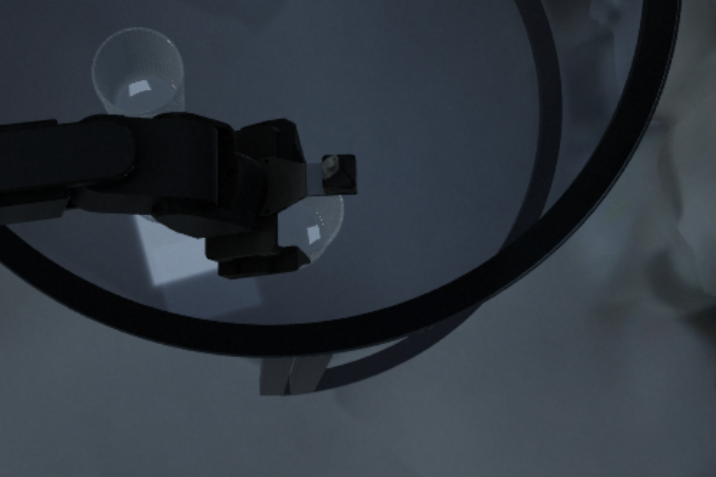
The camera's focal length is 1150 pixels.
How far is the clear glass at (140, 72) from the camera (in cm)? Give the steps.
True span ≈ 7.9 cm
Edges: (92, 72), (184, 72)
Span in pixels = 184 - 92 = 92 px
Distance = focal length × true span / span in pixels = 1150 × 7.9 / 92 = 98.8 cm
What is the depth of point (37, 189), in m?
0.778
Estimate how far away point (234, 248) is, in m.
0.906
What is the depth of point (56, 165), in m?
0.779
